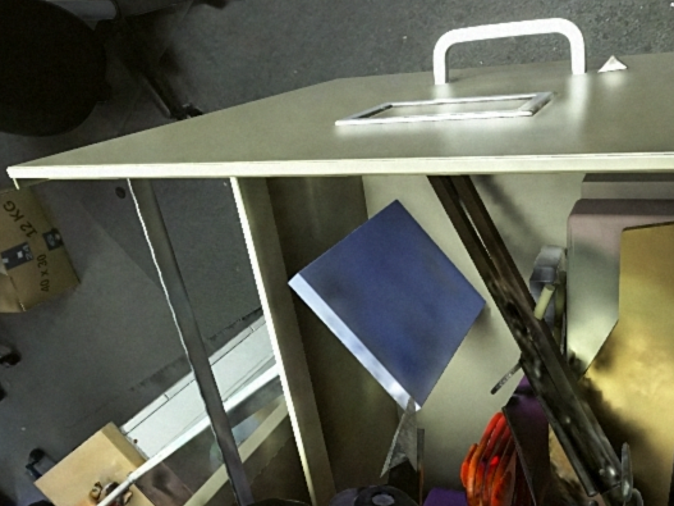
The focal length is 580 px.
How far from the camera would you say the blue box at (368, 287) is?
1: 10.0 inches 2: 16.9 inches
2
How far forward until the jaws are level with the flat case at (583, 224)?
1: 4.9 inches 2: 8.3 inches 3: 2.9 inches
2
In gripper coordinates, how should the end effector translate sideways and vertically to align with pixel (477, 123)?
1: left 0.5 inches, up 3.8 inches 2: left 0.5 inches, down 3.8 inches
1
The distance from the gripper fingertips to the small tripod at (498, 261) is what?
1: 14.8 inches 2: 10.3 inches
2
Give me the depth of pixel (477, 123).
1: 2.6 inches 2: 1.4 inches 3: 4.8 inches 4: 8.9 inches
4
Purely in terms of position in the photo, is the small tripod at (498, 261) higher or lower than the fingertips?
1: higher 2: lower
1
